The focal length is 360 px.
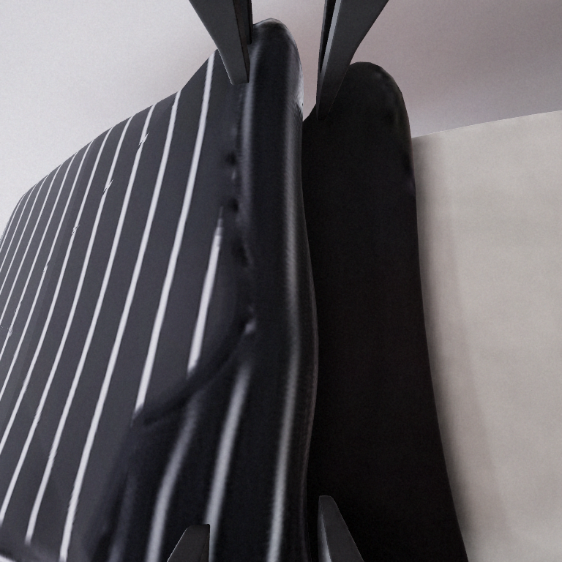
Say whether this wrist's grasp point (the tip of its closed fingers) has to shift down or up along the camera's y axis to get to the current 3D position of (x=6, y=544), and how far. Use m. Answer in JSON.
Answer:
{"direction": "down", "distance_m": 0.017}

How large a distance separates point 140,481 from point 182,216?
0.236 ft

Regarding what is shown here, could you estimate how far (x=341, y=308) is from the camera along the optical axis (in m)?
0.113

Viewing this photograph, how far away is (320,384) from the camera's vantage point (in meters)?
0.109

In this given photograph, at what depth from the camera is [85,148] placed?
0.187 metres

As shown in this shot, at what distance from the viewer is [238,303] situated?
9.4 cm

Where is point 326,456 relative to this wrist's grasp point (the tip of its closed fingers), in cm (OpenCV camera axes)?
(1.5, -1.0, 0.8)

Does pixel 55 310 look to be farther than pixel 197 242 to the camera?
Yes

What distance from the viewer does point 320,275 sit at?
12.2 cm

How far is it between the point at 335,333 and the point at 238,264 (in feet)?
0.122

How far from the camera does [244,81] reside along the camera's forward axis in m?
0.122

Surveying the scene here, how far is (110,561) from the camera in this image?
8.1 cm

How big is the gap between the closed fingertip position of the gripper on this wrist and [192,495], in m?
0.024

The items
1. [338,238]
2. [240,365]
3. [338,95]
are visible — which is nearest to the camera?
[240,365]

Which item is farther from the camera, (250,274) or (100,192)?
(100,192)

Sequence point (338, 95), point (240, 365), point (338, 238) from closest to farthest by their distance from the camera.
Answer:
1. point (240, 365)
2. point (338, 238)
3. point (338, 95)

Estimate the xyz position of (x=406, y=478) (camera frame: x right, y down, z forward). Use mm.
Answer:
(31, 48, 88)

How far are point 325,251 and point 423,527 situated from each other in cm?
8.0

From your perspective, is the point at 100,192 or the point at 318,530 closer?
the point at 318,530

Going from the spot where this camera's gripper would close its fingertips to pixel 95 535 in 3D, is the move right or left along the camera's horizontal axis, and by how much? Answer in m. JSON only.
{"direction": "left", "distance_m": 0.041}

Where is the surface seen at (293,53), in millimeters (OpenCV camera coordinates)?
(5, -82, 131)

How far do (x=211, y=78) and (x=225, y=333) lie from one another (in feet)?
0.315

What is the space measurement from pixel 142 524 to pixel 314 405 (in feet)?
0.159

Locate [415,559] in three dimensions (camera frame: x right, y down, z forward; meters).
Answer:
(0.030, 0.063, 0.082)

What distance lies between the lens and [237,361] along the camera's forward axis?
0.291 ft

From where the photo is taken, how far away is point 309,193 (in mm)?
138

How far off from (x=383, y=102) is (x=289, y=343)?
3.97 inches
